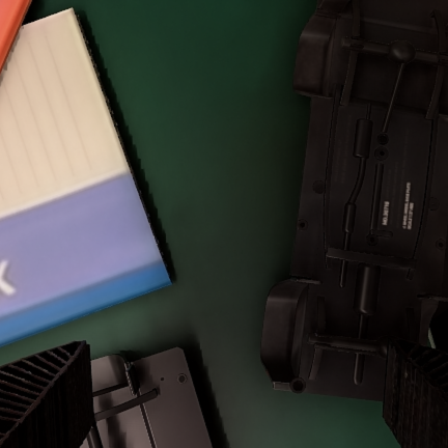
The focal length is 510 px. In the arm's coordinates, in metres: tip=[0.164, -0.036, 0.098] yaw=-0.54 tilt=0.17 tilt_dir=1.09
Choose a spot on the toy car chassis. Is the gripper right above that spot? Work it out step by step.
Toy car chassis: pixel (395, 240)
Going straight down, the gripper lands at: (236, 330)
Offset right in the image ≈ 0.070 m
Offset up in the image ≈ 0.043 m
Image right, in the arm's axes = (cos(yaw), sin(yaw)) = (cos(-0.54), sin(-0.54)) = (0.858, -0.514)
Image up, in the arm's axes = (-sin(yaw), cos(yaw)) = (0.514, 0.858)
Move = offset right × image right + offset up × image up = 0.070 × (0.858, -0.514) + 0.043 × (0.514, 0.858) = (0.082, 0.001) m
New position = tip + move = (0.164, -0.036) + (0.082, 0.001) = (0.246, -0.035) m
Distance to move = √(0.082² + 0.001²) = 0.082 m
Lined up (within 0.02 m)? 0.082 ≥ 0.02, so no
